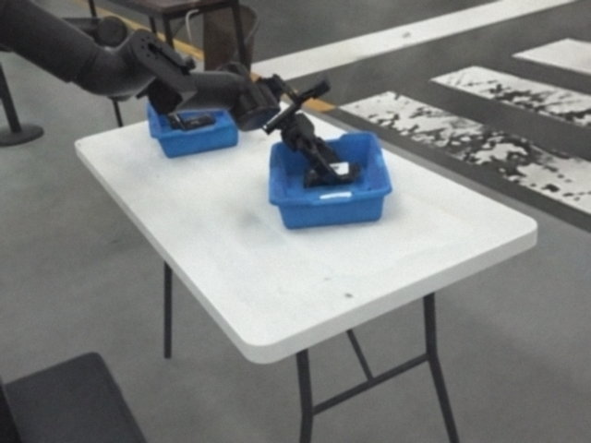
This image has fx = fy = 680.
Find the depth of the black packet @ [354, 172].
The black packet @ [354, 172] sits about 1.5m away.
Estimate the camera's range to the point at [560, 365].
Maybe 2.0m.
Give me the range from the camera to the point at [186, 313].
The camera is 2.5m from the point at [186, 313].
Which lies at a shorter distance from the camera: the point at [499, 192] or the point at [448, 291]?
The point at [448, 291] is in front.
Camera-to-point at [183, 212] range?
The depth is 1.5m.
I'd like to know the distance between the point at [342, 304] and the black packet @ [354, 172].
Around 0.5m.
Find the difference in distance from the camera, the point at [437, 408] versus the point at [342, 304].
The point at [437, 408] is farther by 0.8m.
